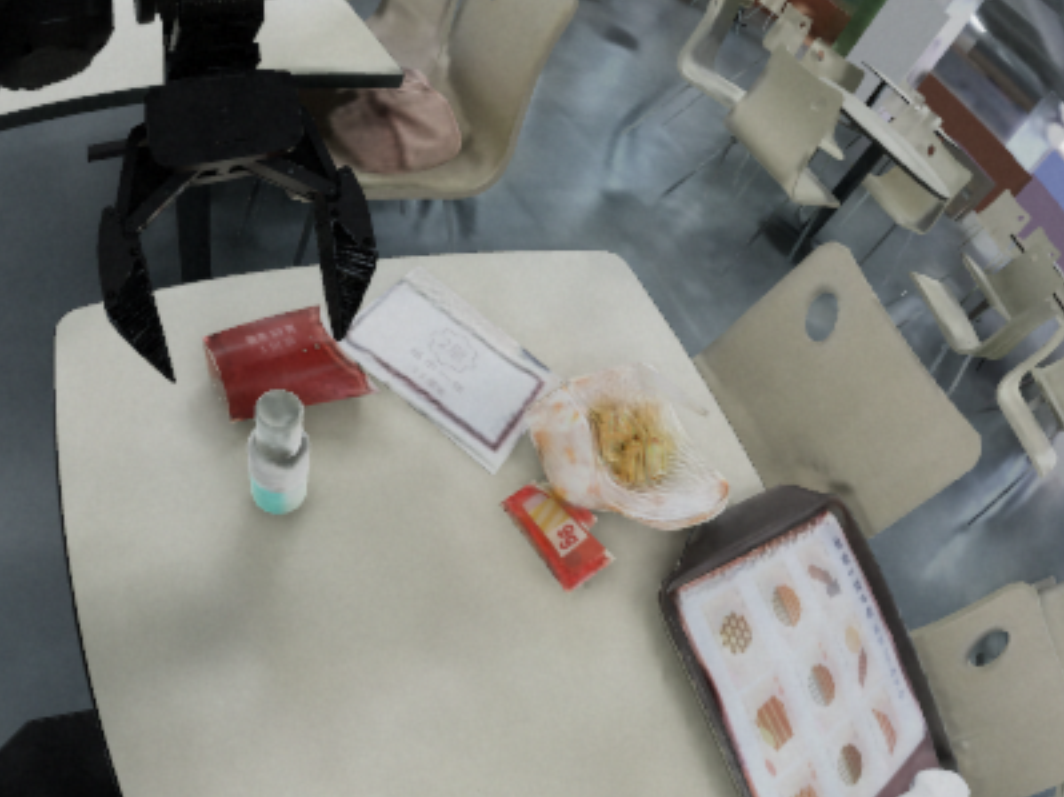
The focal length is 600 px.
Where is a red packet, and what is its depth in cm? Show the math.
Position in the image: (545, 518)
Opposite edges: (527, 485), (594, 572)
Apparent size = √((594 − 527)² + (572 − 485)²) = 110 px
Real size ≈ 8.5 cm
Distance from the camera = focal length × real size / apparent size = 600 × 8.5 / 110 = 46.4 cm
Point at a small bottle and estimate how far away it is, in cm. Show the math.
Position in the image: (270, 491)
Opposite edges: (250, 471), (306, 471)
Apparent size = 306 − 250 = 56 px
Real size ≈ 3.5 cm
Distance from the camera = focal length × real size / apparent size = 600 × 3.5 / 56 = 37.5 cm
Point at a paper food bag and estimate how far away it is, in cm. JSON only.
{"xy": [561, 425], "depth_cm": 43.3}
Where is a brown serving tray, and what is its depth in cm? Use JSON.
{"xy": [772, 523], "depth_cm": 48.9}
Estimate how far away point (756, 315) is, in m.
0.735
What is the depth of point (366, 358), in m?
0.480
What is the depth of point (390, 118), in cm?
101.1
